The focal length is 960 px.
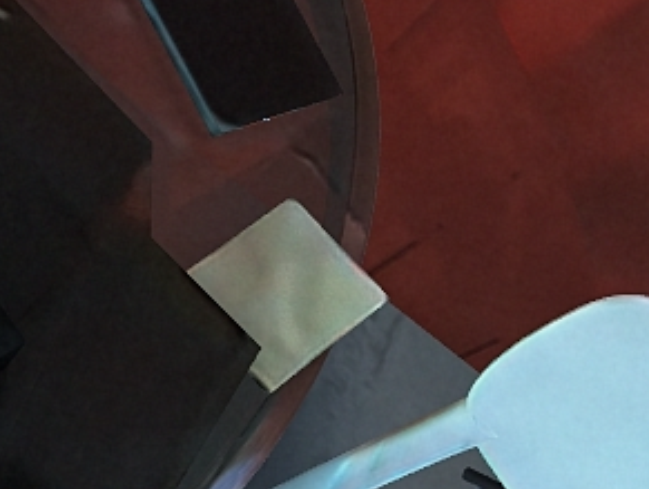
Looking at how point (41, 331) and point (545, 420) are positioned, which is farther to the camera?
point (545, 420)

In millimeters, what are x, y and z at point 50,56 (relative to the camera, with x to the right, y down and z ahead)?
(-113, -77, 391)

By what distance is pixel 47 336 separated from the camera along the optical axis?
337 millimetres

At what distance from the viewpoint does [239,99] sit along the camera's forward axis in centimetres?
42.6

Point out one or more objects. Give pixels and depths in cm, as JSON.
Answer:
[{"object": "black phone", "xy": [273, 50], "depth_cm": 44.6}, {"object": "small flat cream square", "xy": [286, 298], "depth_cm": 40.6}]

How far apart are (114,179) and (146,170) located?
0.54 inches

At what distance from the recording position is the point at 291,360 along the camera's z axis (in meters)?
0.397

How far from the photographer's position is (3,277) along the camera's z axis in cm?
35.1

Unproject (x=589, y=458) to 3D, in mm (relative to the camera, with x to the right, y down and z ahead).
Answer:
(128, 103, 474)

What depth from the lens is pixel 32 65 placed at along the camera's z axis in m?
0.384

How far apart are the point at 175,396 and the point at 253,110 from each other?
138 millimetres

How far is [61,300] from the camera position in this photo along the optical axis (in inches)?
13.67

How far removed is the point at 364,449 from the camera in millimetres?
527

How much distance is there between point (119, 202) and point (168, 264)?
0.103 feet

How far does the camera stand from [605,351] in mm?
448

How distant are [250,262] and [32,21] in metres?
0.136
